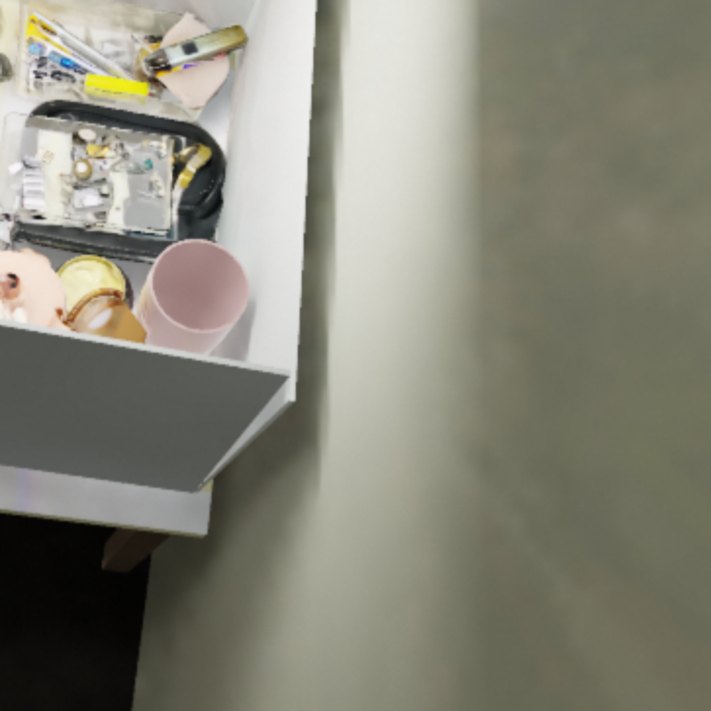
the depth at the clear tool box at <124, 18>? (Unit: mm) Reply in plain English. Along the camera's viewing axis, the clear tool box at <124, 18> is 979 mm out.
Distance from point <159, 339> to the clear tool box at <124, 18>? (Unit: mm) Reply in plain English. The actual distance between the clear tool box at <124, 18> and point <159, 339> is close to 442 mm.
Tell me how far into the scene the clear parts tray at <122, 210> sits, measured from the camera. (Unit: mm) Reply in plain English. From where the picture was taken, the clear parts tray at <122, 210> is about 906 mm away.
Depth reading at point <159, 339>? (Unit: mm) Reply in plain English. The camera depth at point <159, 339> is 727 mm.
